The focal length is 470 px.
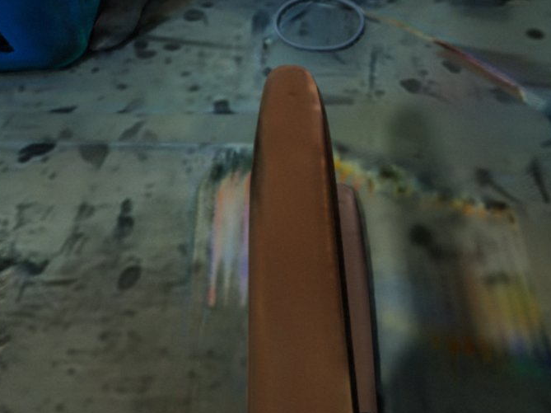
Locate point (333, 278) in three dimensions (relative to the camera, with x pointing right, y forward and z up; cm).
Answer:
(1.3, 10.7, -1.6)

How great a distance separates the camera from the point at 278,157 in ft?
0.400

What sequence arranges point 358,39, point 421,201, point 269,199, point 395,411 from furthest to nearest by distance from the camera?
point 358,39, point 421,201, point 395,411, point 269,199

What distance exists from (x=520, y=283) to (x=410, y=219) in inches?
1.81

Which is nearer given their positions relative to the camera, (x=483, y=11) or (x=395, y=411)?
(x=395, y=411)

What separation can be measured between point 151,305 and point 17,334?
0.154 ft

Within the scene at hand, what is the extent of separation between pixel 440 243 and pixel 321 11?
0.150 meters

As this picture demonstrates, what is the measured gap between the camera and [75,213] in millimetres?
201

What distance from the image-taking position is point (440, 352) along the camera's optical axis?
16.3 cm

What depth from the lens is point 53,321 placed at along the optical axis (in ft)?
0.585

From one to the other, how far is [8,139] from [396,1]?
21.4 cm

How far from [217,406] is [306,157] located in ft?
0.295

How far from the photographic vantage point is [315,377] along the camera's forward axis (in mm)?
97

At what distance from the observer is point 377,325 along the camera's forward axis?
16.9cm

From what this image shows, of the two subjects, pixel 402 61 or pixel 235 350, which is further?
pixel 402 61

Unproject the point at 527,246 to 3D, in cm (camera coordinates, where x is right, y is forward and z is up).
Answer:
(9.8, 17.9, -1.6)

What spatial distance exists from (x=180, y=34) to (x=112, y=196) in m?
0.104

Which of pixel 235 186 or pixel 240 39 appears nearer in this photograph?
pixel 235 186

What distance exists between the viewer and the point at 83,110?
230mm

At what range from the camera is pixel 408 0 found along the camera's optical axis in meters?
0.258

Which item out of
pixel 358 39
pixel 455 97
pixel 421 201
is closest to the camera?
pixel 421 201

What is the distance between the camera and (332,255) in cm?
10.9

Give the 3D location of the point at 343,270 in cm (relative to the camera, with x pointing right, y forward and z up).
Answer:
(1.6, 11.1, -1.5)
